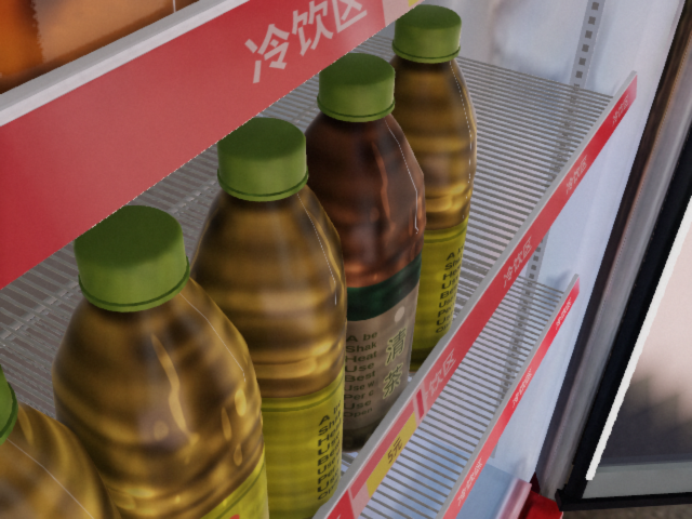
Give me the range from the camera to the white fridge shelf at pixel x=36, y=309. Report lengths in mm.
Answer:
Looking through the camera, the white fridge shelf at pixel x=36, y=309 is about 504 mm away.
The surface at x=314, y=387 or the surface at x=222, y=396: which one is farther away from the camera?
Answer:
In terms of distance to the camera, between the surface at x=314, y=387 and the surface at x=222, y=396 the larger belongs to the surface at x=314, y=387.
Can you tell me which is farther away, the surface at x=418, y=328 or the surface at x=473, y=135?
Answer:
Between the surface at x=418, y=328 and the surface at x=473, y=135, the object deeper in the scene is the surface at x=418, y=328.
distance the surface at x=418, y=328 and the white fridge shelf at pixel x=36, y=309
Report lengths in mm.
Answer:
The straight-line distance between the surface at x=418, y=328 and the white fridge shelf at pixel x=36, y=309 is 254 mm.
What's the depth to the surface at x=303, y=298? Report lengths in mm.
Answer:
Relative to the camera, the surface at x=303, y=298 sits at a depth of 278 mm.
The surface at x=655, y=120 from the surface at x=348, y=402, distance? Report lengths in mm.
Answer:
Straight-line distance, the surface at x=655, y=120 to the surface at x=348, y=402: 532 mm.
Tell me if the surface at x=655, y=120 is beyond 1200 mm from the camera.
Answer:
No.
